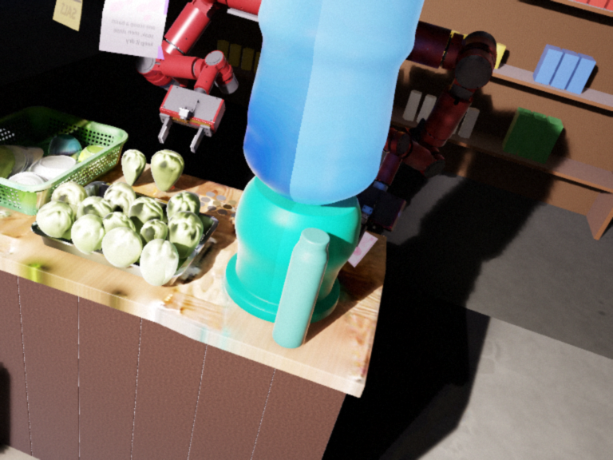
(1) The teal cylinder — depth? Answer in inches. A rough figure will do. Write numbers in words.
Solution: Forty inches.
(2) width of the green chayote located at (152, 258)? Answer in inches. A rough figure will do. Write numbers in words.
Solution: Three inches.
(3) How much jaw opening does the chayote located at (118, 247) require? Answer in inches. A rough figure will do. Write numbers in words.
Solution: Three inches.
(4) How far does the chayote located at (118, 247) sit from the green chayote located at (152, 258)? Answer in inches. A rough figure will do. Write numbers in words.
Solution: Three inches.
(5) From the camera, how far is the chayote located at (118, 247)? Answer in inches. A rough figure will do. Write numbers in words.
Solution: Forty-one inches.
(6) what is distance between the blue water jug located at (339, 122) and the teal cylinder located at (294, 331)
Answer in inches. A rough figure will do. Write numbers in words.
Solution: Sixteen inches.
